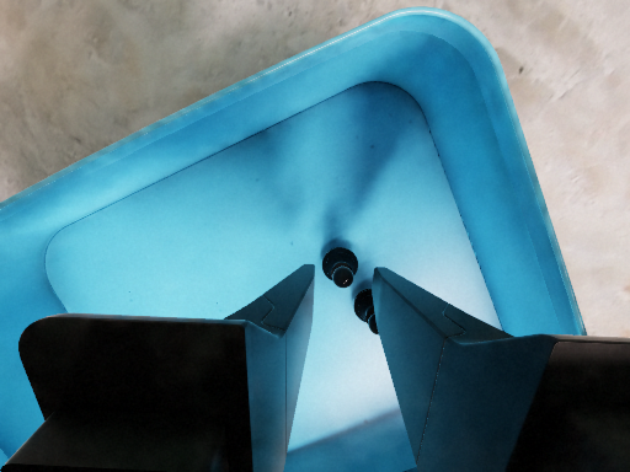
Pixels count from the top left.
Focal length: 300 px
- closer to viewer point <410, 380> vs the black chess pawn seen at <342, 274>: Point <410, 380>.
- camera depth of point <1, 224>: 0.093 metres.
- point <405, 296> distance from viewpoint: 0.078 metres.
- camera-to-point <73, 112> distance: 0.128 metres.
- point <389, 151> z distance from camera: 0.125 metres.
